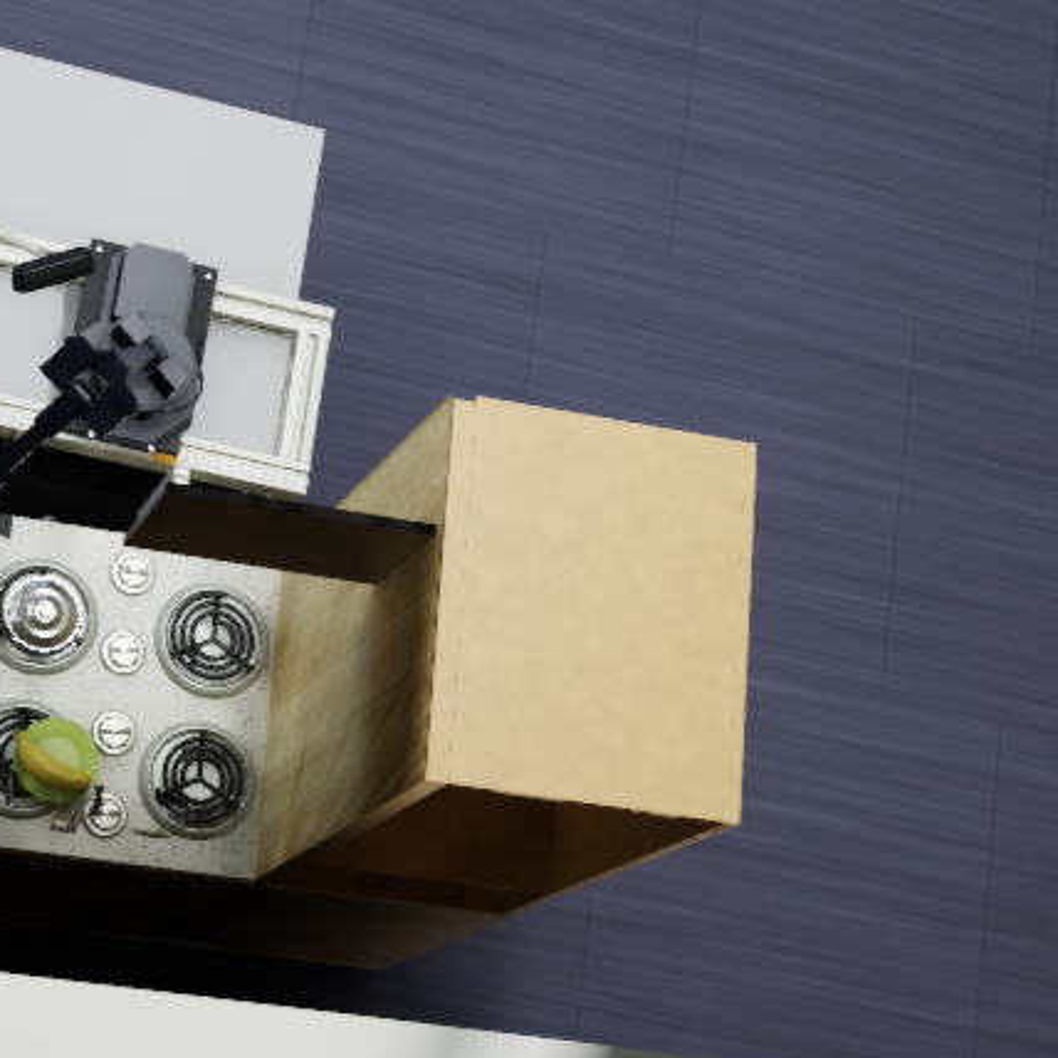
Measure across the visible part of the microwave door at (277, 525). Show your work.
Real span ≈ 27.8 cm
Edges: (143, 505), (422, 548)
Span in pixels = √((422 − 143)² + (548 − 505)²) = 282 px
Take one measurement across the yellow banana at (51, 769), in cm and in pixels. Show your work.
Real span ≈ 8.5 cm
Edges: (17, 747), (81, 788)
Span in pixels = √((81 − 17)² + (788 − 747)²) = 76 px
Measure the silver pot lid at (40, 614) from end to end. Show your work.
Real span ≈ 8.7 cm
Edges: (10, 630), (76, 597)
Span in pixels = √((76 − 10)² + (630 − 597)²) = 74 px
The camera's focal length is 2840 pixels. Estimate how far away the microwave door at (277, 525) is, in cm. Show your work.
Depth = focal length × real span / span in pixels = 2840 × 27.8 / 282 = 280.0 cm
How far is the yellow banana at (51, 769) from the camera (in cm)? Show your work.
Depth = focal length × real span / span in pixels = 2840 × 8.5 / 76 = 317.6 cm
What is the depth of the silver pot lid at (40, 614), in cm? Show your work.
Depth = focal length × real span / span in pixels = 2840 × 8.7 / 74 = 333.9 cm
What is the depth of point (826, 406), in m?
4.26
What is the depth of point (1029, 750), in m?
4.21
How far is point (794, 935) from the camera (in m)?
4.05
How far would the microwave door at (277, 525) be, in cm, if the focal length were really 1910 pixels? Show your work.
Depth = focal length × real span / span in pixels = 1910 × 27.8 / 282 = 188.3 cm
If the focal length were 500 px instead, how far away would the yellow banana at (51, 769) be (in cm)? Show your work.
Depth = focal length × real span / span in pixels = 500 × 8.5 / 76 = 55.9 cm
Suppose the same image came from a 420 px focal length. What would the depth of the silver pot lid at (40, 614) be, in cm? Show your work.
Depth = focal length × real span / span in pixels = 420 × 8.7 / 74 = 49.4 cm
